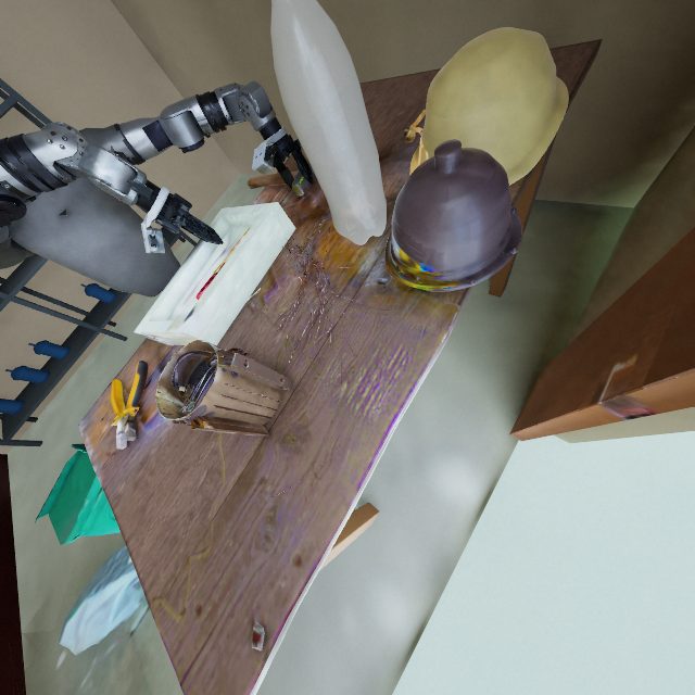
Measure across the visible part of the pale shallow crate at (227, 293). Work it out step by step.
Physical size ~ 40.6 cm
Edges: (170, 345), (271, 203)
Size in pixels = sqrt((271 - 170)**2 + (345 - 203)**2) = 174 px
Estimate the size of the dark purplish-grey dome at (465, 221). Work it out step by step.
Physical size ~ 18.5 cm
Edges: (395, 202), (521, 236)
Size in pixels = sqrt((521 - 395)**2 + (236 - 202)**2) = 131 px
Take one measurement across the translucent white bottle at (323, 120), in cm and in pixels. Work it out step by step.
Physical size ~ 10.1 cm
Edges: (293, 129), (365, 109)
Size in pixels = sqrt((365 - 293)**2 + (129 - 109)**2) = 75 px
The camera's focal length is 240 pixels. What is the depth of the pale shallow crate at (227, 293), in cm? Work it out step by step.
Depth = focal length * physical size / size in pixels = 240 * 40.6 / 174 = 56.0 cm
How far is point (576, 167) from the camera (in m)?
1.076
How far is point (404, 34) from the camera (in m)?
1.016
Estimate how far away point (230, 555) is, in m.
0.356
